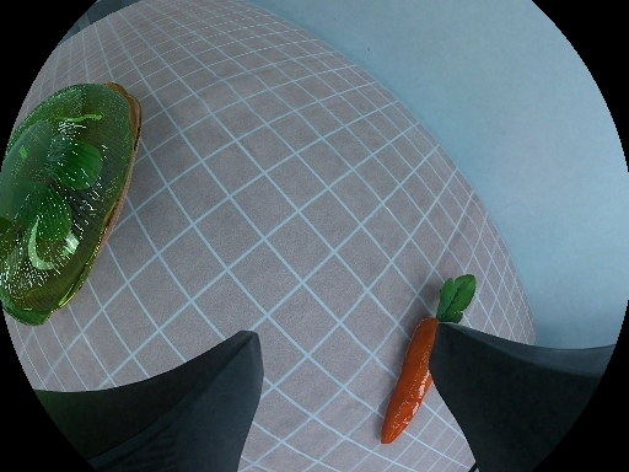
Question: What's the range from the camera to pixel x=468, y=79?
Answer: ~19.2 cm.

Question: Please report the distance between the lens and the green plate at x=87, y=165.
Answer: ~8.5 cm.

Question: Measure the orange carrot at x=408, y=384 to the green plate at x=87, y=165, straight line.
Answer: ~30.8 cm.

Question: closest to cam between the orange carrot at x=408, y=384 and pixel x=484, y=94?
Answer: The orange carrot at x=408, y=384.

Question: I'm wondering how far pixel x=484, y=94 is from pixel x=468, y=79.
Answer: ~2.9 cm.

